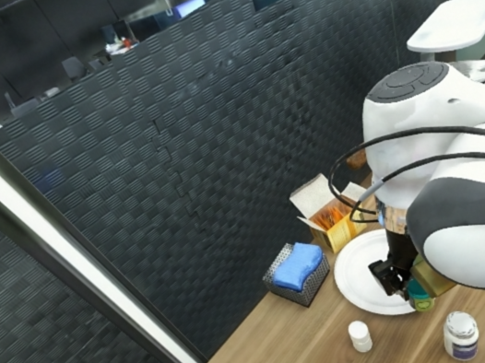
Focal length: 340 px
Looking at this picture, how long is the blue sponge at pixel (292, 278)? Reply in plain English.

Physically, the blue sponge at pixel (292, 278) is about 4.5 inches in length.

Find the true width of the blue sponge at pixel (292, 278). Reply in plain English.

The width across the blue sponge at pixel (292, 278) works out to 2.4 inches.

Work out how far the blue sponge at pixel (292, 278) is from the camera's viewpoint. Reply in plain English.

Seen from the camera, the blue sponge at pixel (292, 278) lies at a depth of 27.3 inches.

